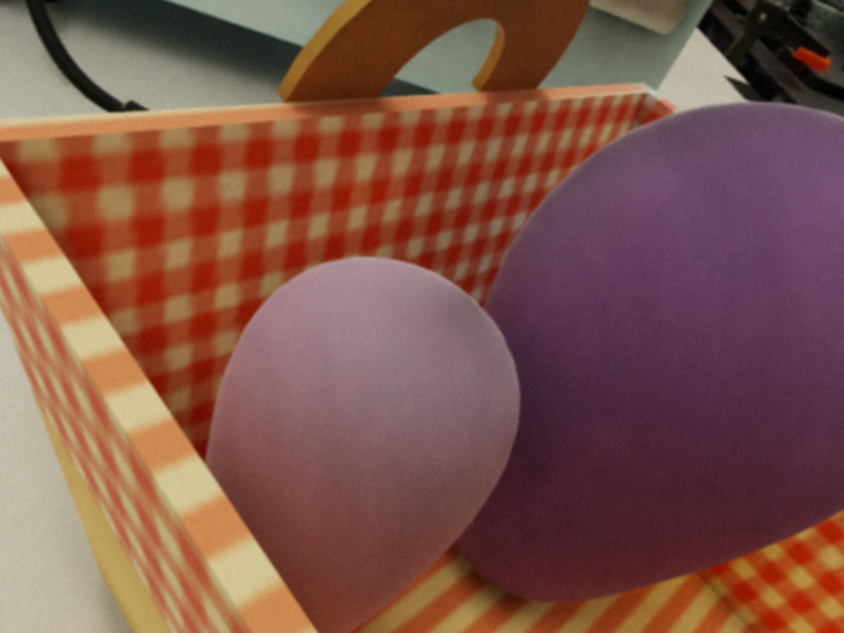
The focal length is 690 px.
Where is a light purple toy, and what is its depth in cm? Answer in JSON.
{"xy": [404, 362], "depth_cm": 8.3}
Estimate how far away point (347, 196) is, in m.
0.140
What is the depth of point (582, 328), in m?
0.114
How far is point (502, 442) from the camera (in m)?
0.091
